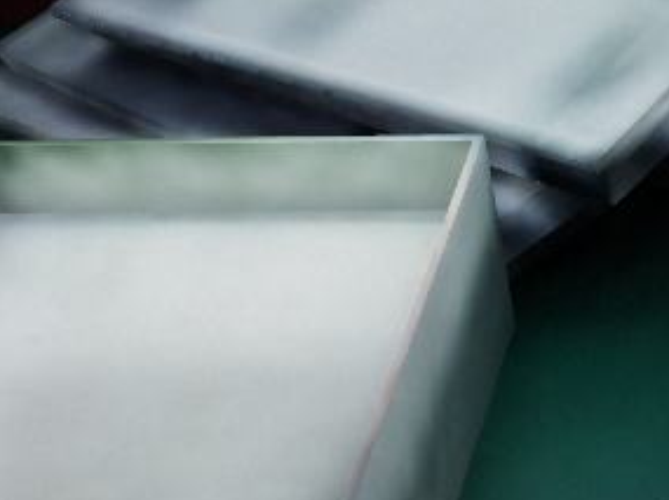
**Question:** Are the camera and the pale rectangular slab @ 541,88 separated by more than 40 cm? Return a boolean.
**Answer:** True

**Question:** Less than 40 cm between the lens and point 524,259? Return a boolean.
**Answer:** False

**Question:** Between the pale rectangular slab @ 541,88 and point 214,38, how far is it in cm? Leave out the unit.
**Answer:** 8.5

